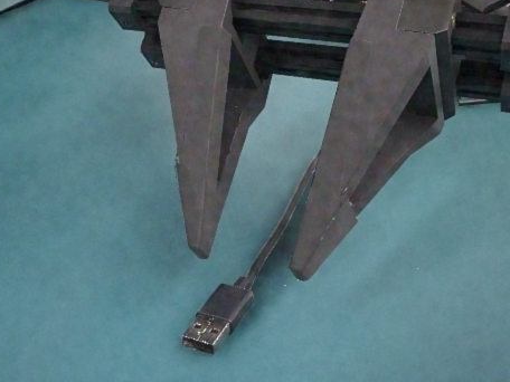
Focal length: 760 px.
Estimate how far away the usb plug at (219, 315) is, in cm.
27.3
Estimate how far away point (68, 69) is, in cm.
50.2
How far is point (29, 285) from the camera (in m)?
0.291
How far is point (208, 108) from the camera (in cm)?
25.5
